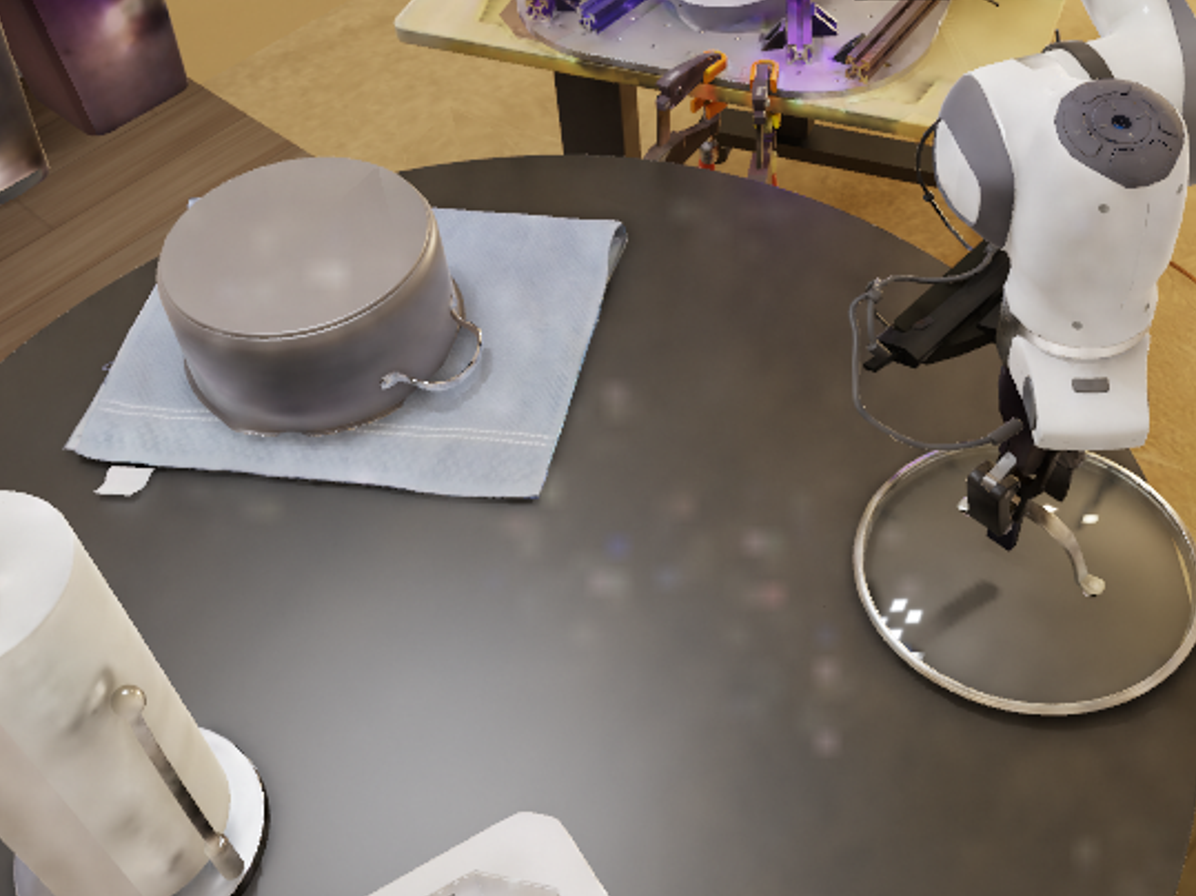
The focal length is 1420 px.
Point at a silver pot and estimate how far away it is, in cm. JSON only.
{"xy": [311, 304], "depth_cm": 114.4}
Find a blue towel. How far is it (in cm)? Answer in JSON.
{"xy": [500, 411], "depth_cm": 119.9}
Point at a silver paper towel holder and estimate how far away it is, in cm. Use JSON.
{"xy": [245, 784], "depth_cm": 97.4}
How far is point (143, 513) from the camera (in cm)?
116.0
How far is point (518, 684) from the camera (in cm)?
102.8
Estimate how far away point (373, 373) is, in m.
1.177
